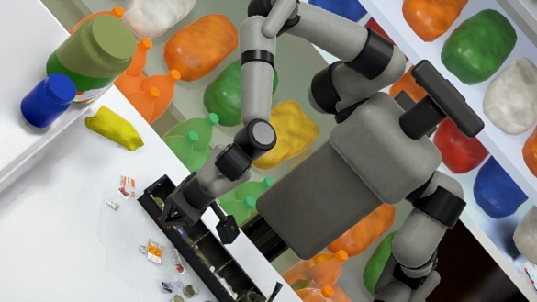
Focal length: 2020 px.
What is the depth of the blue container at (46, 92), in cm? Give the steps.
Physical span ≈ 11.0 cm
Opposite edges: (27, 121), (70, 79)
Span in pixels = √((70 − 27)² + (121 − 79)²) = 60 px
Distance from the camera = focal length × physical span / span in pixels = 2020 × 11.0 / 60 = 370.3 cm
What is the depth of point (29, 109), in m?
3.670
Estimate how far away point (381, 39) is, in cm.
392.8
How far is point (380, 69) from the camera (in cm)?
392.1
